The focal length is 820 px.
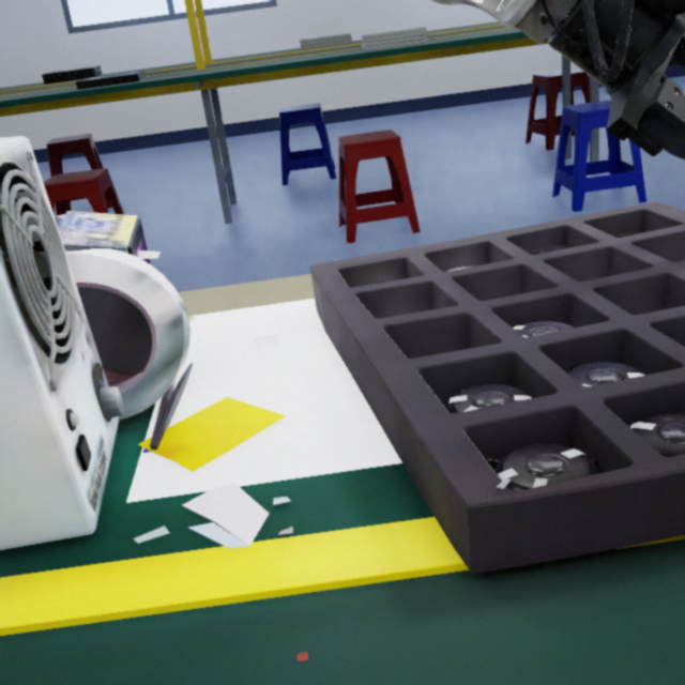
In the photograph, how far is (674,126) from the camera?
559 mm

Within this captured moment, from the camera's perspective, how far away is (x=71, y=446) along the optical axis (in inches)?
17.00

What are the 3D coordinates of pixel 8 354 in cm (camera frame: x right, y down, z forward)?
(-16.1, 0.6, 39.3)

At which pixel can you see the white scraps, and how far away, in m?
[216, 507], 0.450 m

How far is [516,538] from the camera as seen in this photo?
0.369 meters

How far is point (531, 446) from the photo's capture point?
1.385 ft

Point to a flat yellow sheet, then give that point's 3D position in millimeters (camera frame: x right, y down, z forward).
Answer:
(179, 444), at (-104, 65, 521)

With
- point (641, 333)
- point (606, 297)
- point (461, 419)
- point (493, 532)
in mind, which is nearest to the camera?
point (493, 532)

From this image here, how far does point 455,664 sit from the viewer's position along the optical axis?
334 millimetres

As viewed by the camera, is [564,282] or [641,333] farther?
[564,282]

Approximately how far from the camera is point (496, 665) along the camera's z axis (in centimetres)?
33.1

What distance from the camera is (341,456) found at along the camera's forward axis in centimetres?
48.7

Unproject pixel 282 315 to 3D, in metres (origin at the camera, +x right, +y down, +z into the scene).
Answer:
(-0.054, -0.024, 0.722)

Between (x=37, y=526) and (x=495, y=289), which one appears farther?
(x=495, y=289)

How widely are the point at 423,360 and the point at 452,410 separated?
0.043m

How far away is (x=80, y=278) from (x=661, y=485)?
367 millimetres

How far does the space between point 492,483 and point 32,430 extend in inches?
9.01

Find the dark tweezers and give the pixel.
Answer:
(167, 414)

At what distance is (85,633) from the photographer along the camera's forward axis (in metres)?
0.378

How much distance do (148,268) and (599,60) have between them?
32.1 centimetres
